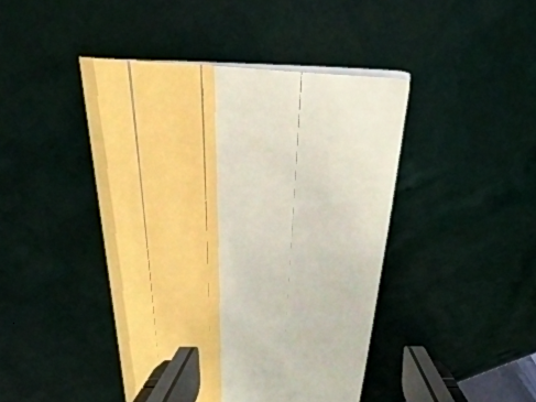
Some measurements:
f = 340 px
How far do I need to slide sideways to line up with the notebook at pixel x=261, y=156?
2.0 cm left or so.
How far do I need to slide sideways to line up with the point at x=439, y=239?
7.6 cm right or so.
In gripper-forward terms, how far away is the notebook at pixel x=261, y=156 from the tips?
The notebook at pixel x=261, y=156 is 3.6 cm ahead.
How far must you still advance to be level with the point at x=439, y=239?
4.7 cm or so.
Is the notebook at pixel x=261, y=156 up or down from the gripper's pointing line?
It's up.
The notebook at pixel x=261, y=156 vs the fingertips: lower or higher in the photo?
In the photo, the notebook at pixel x=261, y=156 appears higher than the fingertips.
